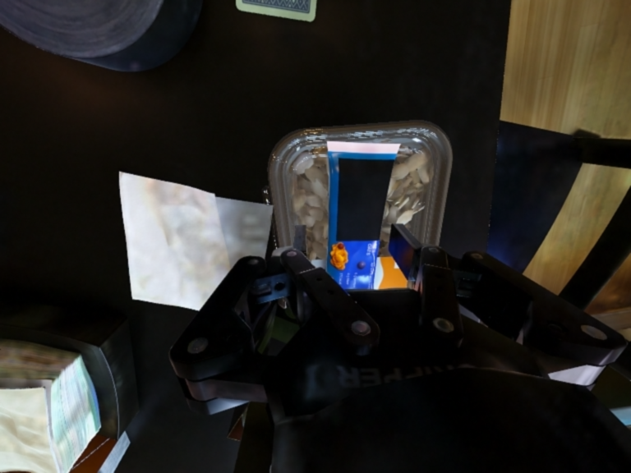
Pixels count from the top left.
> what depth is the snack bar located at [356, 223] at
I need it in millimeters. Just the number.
188
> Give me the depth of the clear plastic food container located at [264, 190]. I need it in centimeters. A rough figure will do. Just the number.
19
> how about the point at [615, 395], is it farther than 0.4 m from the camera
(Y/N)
Y
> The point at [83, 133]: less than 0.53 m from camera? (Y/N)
Y
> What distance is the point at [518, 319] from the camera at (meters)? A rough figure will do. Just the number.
0.10
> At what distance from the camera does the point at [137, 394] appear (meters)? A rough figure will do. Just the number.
0.40
